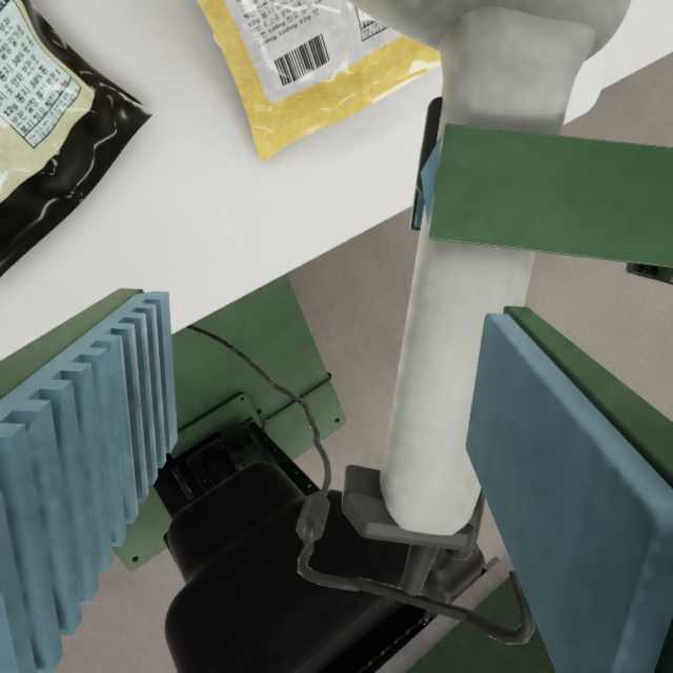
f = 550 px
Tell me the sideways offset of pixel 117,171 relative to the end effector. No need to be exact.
left by 6 in
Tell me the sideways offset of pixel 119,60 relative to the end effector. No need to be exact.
left by 5 in
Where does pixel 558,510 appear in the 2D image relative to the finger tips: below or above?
below
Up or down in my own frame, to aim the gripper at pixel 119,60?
up
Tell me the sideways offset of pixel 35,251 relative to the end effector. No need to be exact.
left by 8 in
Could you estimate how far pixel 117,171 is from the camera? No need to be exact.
14 in
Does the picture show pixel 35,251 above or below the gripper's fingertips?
above
